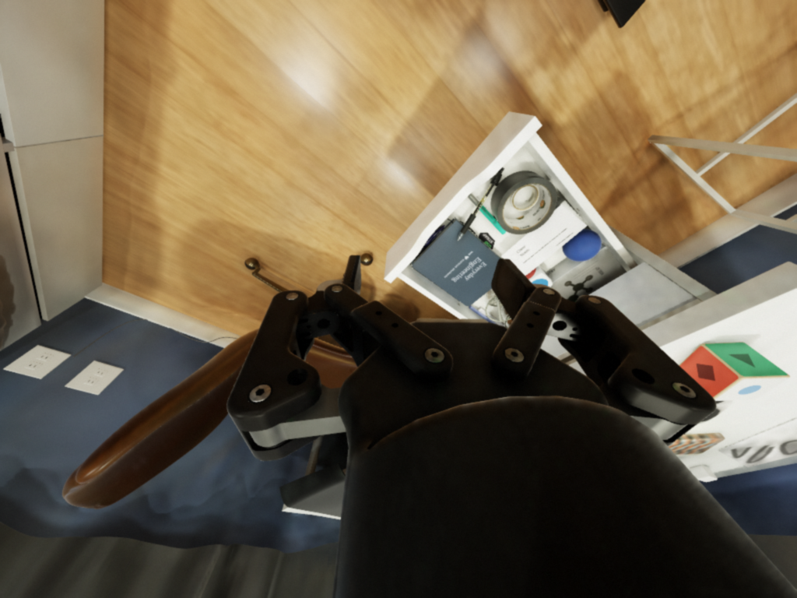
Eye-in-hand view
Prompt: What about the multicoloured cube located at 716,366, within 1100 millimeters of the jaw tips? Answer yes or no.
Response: Yes.

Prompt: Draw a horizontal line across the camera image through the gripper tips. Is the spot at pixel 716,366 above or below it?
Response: Below.

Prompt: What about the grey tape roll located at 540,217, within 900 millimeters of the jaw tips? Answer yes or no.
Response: Yes.

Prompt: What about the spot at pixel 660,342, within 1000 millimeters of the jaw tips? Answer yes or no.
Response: Yes.

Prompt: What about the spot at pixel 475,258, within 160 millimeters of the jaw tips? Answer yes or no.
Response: No.

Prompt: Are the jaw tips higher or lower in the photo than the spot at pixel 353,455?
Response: Higher.

